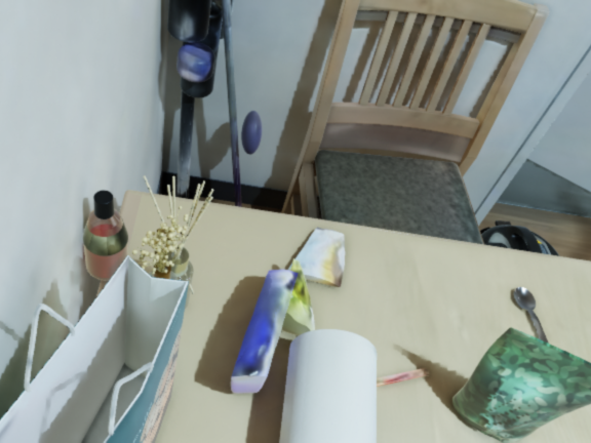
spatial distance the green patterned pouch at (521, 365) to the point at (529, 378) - 22 millimeters
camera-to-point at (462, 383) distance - 857 millimeters
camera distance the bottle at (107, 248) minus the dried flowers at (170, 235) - 154 millimeters
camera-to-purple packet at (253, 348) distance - 724 millimeters
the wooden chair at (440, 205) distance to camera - 1563 millimeters
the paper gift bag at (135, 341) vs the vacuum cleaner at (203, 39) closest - The paper gift bag
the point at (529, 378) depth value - 722 millimeters
